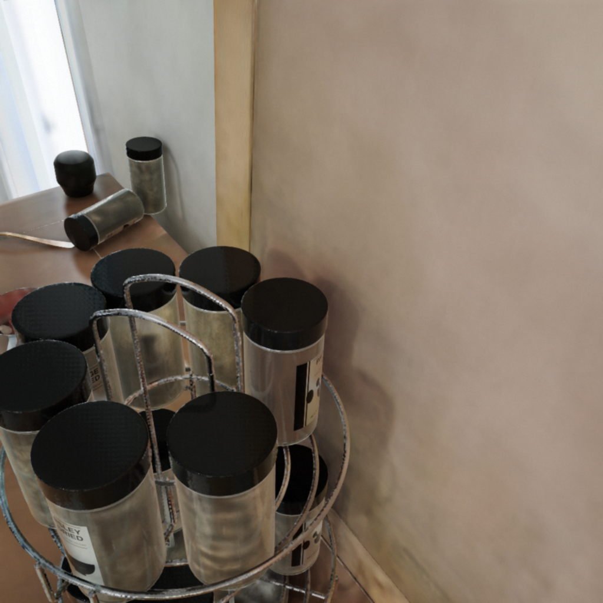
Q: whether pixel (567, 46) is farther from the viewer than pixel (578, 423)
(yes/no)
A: No
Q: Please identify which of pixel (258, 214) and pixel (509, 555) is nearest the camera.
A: Pixel (509, 555)
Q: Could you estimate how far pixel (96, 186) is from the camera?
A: 34.0 inches
